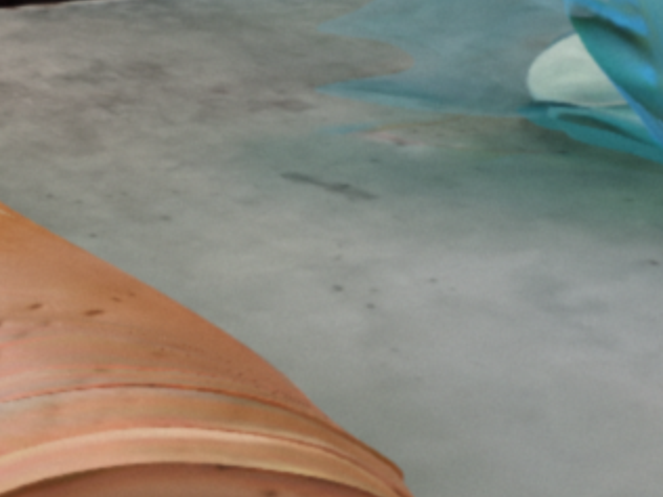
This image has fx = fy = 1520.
Prompt: depth of the point at (103, 323)
(in centimeters)
Response: 39.4

Prompt: how far between the point at (288, 468) and the point at (345, 445)
(in centimeters)
Response: 2.0

Prompt: Which of the point at (288, 468) and the point at (95, 286) is the camera farther from?
Response: point at (95, 286)

Prompt: Depth of the point at (57, 382) from the viewer? (in centimeters)
Response: 37.3

Prompt: i need the depth for the point at (89, 414)
(in centimeters)
Response: 36.1

Prompt: How far from the camera would you say the point at (345, 445) is? (in centimeters)
Response: 35.6

